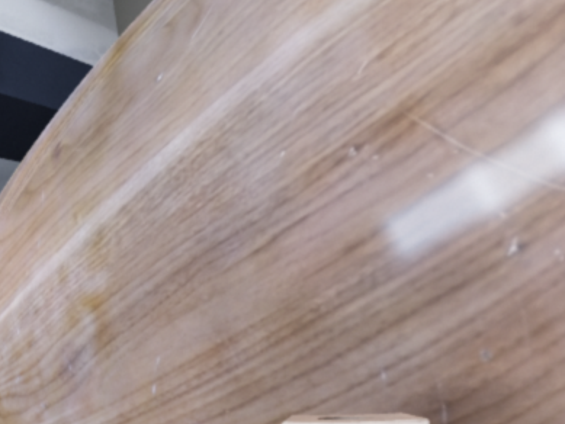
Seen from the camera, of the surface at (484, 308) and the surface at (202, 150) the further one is the surface at (202, 150).
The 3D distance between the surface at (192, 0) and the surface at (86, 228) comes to 16.0 cm.
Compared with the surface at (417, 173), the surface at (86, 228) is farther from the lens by 11.6 cm.
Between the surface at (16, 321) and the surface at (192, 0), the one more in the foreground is the surface at (192, 0).
